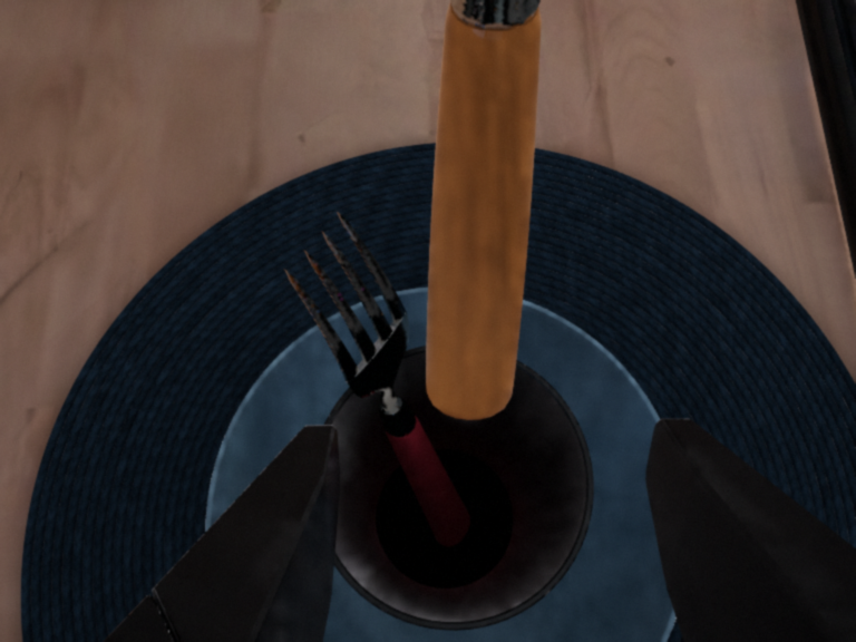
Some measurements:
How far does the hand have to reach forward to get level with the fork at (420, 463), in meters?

0.120 meters.

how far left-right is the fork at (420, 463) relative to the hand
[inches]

0.4 inches left.

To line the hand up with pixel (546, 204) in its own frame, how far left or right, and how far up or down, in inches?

2.0 inches right; 3.2 inches down.

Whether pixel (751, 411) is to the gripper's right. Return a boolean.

True

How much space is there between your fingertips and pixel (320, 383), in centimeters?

22.8 centimeters.

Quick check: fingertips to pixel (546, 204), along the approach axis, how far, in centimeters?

28.5 centimeters.

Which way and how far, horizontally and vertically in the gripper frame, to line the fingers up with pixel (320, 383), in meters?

0.053 meters left; 0.121 meters down.

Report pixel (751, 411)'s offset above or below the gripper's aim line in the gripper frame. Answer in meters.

0.148 meters down.

